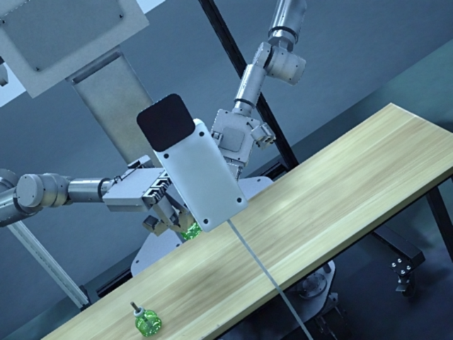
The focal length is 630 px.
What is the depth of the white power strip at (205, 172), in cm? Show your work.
True size ≈ 9.2 cm
Edge pixels: (176, 190), (225, 161)
Size in the image = √((225 - 176)² + (190 - 161)²) = 57 px
Distance = focal length · true size / size in the image = 630 · 9.2 / 57 = 101.7 cm
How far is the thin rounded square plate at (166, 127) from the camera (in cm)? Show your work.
True size ≈ 7.6 cm
Edge pixels: (144, 135), (187, 110)
Size in the image = √((187 - 144)² + (135 - 110)²) = 50 px
Distance = focal length · true size / size in the image = 630 · 7.6 / 50 = 95.8 cm
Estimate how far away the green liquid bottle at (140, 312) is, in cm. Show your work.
True size ≈ 8.0 cm
Edge pixels: (131, 301), (156, 332)
Size in the image = √((156 - 131)² + (332 - 301)²) = 40 px
Distance = focal length · true size / size in the image = 630 · 8.0 / 40 = 126.0 cm
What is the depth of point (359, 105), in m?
2.87
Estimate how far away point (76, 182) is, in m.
1.29
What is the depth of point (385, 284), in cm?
196.8
